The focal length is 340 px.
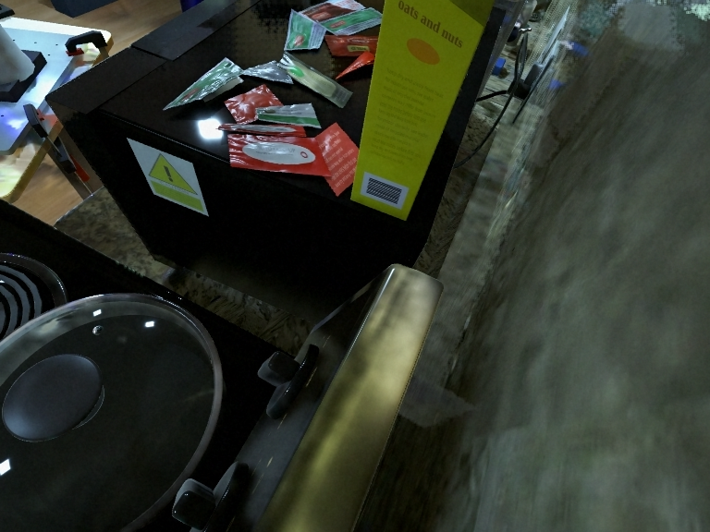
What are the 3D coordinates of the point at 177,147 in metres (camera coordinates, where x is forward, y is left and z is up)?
(0.284, 0.148, 0.099)

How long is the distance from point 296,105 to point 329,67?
83mm

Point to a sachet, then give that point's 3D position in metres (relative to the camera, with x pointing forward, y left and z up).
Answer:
(347, 49), at (0.385, 0.009, 0.244)

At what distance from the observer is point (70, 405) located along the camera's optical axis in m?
0.24

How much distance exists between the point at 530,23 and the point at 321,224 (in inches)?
55.43

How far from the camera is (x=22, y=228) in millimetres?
473

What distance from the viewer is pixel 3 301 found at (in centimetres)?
44.2

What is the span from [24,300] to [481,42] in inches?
25.67

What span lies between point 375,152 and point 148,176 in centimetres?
24.6

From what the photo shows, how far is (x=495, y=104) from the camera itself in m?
0.91

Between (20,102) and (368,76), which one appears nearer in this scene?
(368,76)

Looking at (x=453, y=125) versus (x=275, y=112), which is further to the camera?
(x=453, y=125)

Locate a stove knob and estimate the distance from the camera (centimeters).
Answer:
(194,503), 15.0 centimeters

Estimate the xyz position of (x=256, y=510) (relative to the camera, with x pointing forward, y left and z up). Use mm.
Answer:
(126, 36, -90)

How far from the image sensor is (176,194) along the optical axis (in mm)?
345

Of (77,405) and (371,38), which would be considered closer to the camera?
(77,405)

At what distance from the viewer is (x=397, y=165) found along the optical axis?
0.23m

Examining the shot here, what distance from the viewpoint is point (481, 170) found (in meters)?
0.76

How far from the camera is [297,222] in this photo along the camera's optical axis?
11.97 inches
